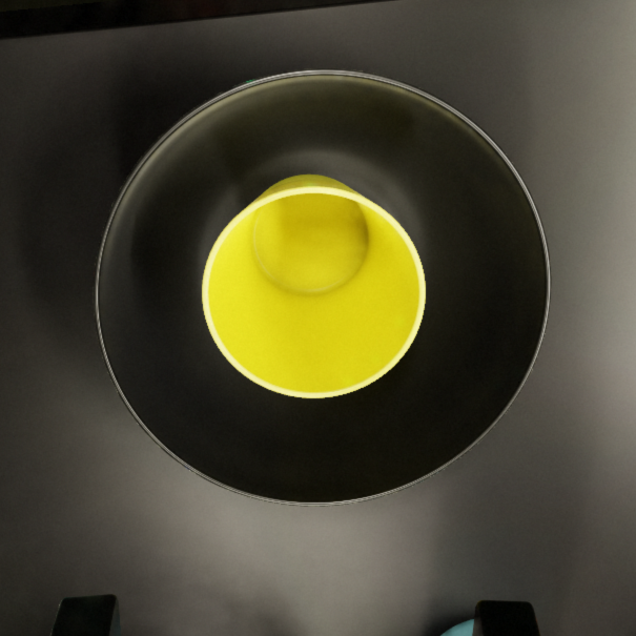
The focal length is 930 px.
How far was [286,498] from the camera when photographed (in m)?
0.380

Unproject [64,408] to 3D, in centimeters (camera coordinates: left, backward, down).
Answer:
(12.1, -43.7, 4.3)

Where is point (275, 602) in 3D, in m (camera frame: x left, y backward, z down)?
(0.022, -0.475, 0.147)

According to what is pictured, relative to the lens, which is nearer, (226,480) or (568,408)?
(226,480)

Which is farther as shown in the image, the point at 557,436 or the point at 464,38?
the point at 557,436

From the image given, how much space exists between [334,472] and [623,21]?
0.221 m

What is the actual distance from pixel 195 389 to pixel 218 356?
0.020 metres

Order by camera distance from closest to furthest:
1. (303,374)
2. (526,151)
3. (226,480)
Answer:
(303,374) → (226,480) → (526,151)

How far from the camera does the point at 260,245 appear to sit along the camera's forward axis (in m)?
0.404

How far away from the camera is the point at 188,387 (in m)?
0.403

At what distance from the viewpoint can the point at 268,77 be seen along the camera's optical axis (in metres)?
0.323

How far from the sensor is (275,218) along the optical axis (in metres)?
0.400

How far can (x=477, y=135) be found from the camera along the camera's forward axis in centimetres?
33.4

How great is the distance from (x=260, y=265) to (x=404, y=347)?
9.6 centimetres

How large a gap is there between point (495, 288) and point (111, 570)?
240 mm

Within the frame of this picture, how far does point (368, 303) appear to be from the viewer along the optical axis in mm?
381

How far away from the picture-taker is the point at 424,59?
1.275 feet

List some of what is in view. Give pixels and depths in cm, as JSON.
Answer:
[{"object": "yellow cup", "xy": [329, 307], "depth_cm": 39.8}]
